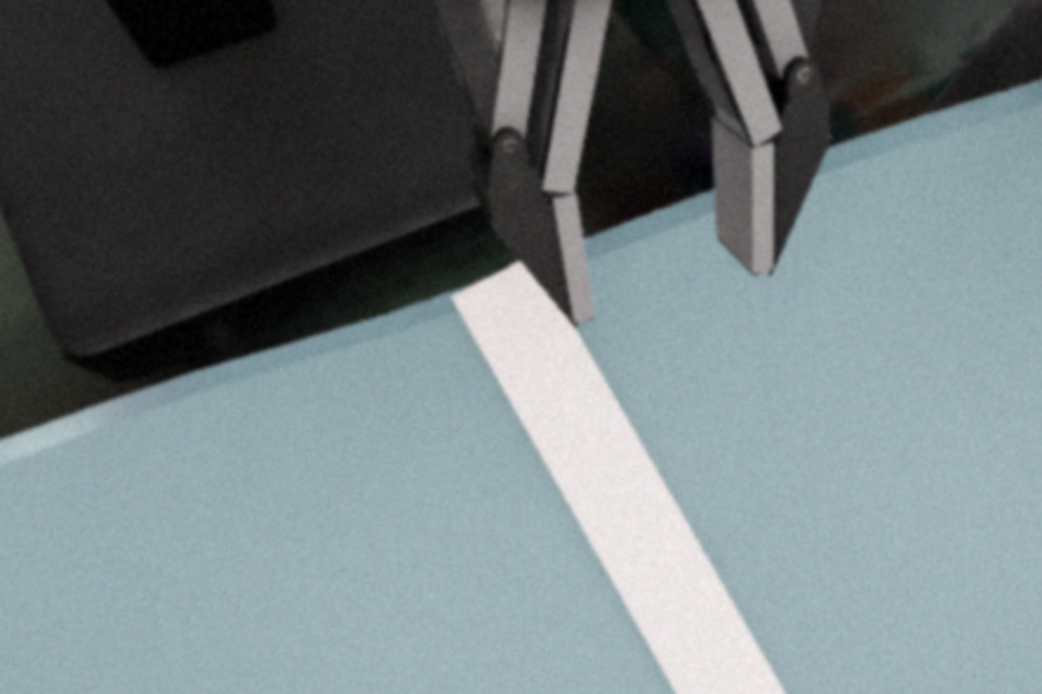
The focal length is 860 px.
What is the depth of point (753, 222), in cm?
23.4
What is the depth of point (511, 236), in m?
0.218
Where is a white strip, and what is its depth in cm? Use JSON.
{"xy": [589, 452], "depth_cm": 32.1}
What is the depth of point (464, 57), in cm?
19.4
